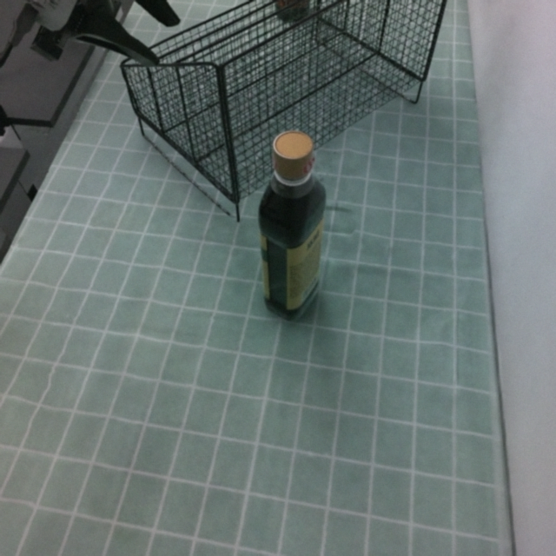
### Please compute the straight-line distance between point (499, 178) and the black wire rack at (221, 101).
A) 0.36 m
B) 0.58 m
A) 0.36 m

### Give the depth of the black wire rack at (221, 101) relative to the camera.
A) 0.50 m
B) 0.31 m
A) 0.50 m

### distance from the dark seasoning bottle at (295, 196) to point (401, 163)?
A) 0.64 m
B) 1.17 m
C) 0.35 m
C) 0.35 m

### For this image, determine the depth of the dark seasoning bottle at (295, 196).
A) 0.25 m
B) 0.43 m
B) 0.43 m

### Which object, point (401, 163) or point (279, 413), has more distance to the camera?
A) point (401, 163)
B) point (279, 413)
A) point (401, 163)

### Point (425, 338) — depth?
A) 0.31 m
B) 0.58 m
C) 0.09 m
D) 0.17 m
B) 0.58 m

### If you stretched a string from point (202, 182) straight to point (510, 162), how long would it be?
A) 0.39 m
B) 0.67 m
A) 0.39 m

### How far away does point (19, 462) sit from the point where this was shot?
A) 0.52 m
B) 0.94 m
A) 0.52 m

